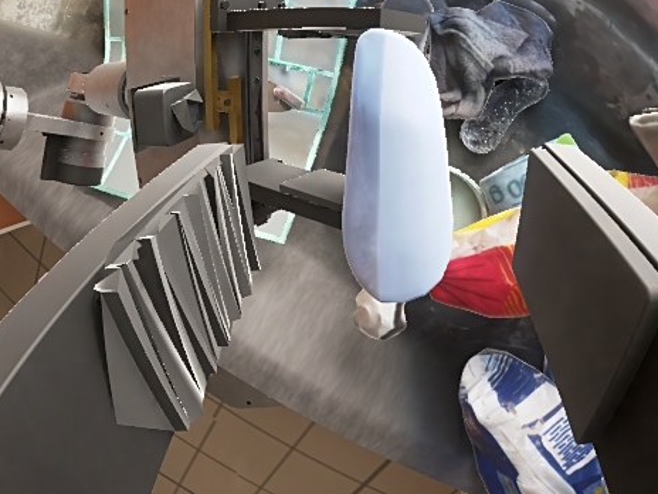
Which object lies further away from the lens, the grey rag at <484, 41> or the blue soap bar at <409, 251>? The more distant is the grey rag.
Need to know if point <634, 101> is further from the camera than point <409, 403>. No
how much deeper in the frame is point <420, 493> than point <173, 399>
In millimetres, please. Around 1459 mm, I think.
